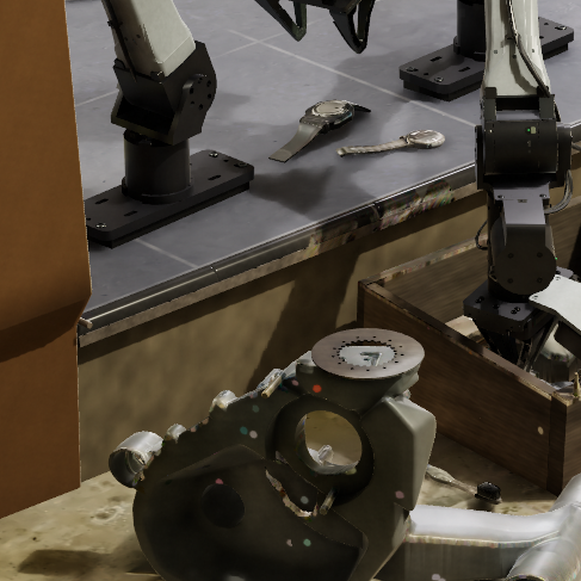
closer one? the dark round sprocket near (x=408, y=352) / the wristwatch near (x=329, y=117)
the dark round sprocket
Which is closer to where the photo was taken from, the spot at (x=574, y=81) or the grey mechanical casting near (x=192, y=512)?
the grey mechanical casting near (x=192, y=512)
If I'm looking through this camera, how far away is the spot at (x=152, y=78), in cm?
386 cm
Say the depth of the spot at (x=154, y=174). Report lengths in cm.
390 cm
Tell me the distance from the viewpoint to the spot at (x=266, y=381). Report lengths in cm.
353 cm
